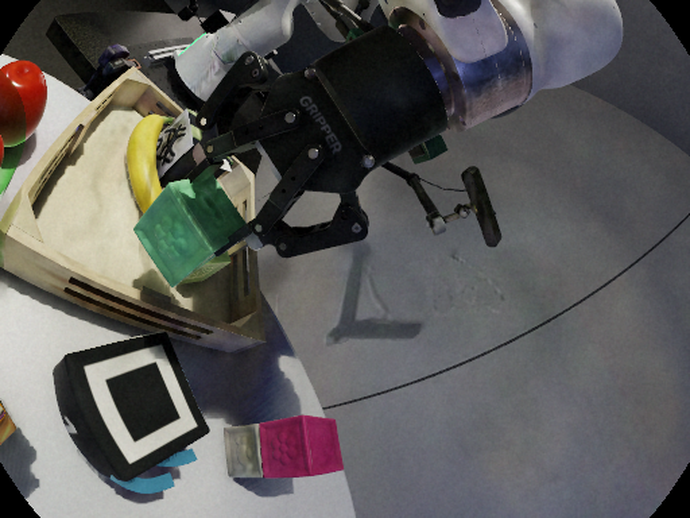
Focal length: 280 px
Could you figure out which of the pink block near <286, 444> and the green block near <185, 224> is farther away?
pink block
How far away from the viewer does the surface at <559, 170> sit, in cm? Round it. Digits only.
79
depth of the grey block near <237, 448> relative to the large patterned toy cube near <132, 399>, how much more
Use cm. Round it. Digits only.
10
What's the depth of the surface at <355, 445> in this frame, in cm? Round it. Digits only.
64
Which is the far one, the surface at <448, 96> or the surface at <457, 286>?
surface at <457, 286>
